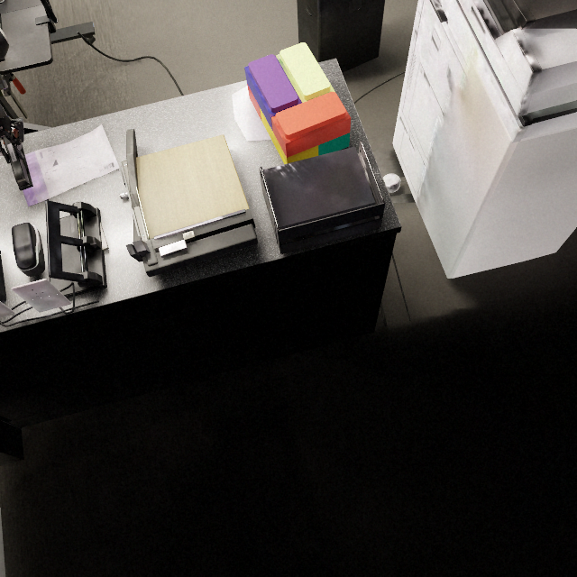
> The spot at [279, 14] and the black tray at [292, 241]: which of them is farther from the lens?
the spot at [279, 14]
> Can you tell if the paper trimmer at [178, 223] is more than 3.8 meters away from the camera?
no
> Checking: how far is the red big brick at [330, 114] from my camera right now?
1.65 meters
